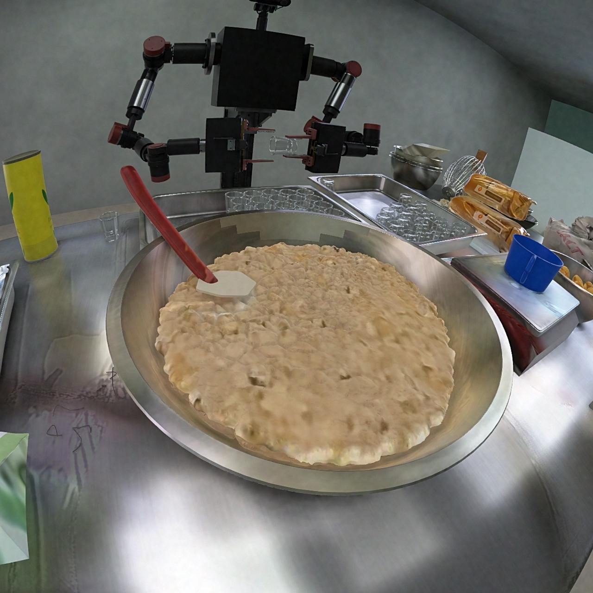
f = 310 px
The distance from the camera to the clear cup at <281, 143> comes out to 27 inches.
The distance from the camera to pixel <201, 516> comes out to 9 inches.
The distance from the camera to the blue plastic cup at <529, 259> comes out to 19 inches.
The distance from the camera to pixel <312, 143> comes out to 29 inches.
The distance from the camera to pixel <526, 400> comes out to 15 inches.
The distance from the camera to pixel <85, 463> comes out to 10 inches.
